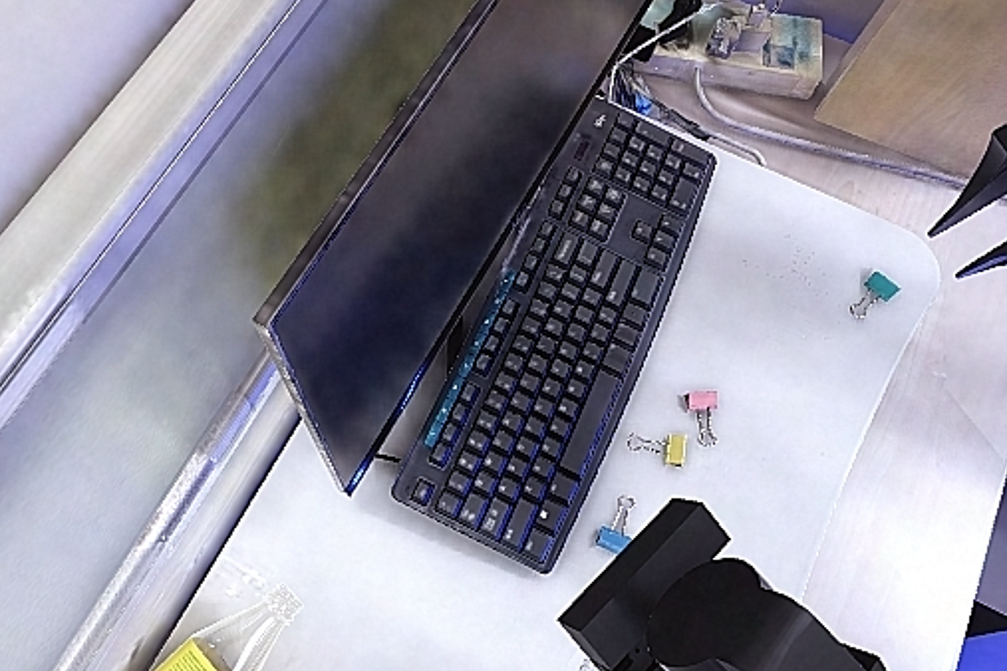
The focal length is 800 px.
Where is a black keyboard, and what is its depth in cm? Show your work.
Location: (576, 360)
Edge pixels: (488, 294), (641, 370)
Apparent size = sqrt((641 - 488)^2 + (370 - 294)^2) = 171 px
Actual size ≈ 15.0 cm
Distance = focal length * actual size / apparent size = 800 * 15.0 / 171 = 70.2 cm
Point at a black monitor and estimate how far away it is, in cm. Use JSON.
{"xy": [555, 26], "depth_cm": 46.3}
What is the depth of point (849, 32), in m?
0.925
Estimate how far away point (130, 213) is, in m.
0.336
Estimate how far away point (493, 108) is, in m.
0.427
